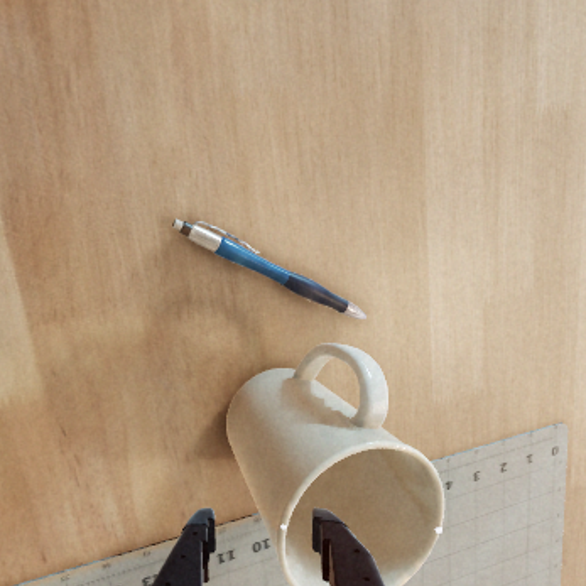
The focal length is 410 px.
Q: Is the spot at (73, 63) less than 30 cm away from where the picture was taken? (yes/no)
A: Yes.
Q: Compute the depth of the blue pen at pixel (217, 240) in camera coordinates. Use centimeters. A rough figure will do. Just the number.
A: 22
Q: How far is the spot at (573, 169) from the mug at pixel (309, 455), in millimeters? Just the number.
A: 292
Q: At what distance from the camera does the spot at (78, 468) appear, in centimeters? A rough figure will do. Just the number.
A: 23
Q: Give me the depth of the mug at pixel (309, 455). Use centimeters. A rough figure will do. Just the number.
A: 18
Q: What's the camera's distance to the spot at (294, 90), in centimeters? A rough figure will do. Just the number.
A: 24
